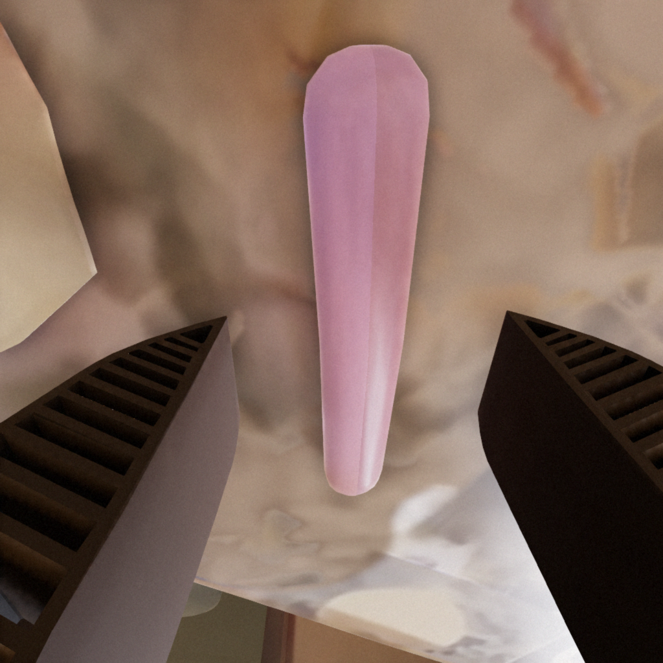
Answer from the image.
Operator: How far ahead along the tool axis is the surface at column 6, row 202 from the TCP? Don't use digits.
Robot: nine millimetres
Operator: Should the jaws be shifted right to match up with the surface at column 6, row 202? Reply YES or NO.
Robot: NO
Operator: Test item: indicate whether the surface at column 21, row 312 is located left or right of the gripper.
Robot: left
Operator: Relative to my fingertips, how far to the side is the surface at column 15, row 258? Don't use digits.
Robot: sixty-five millimetres to the left
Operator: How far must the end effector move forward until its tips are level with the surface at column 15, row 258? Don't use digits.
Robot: ten millimetres
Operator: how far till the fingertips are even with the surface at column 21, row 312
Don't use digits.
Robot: nine millimetres
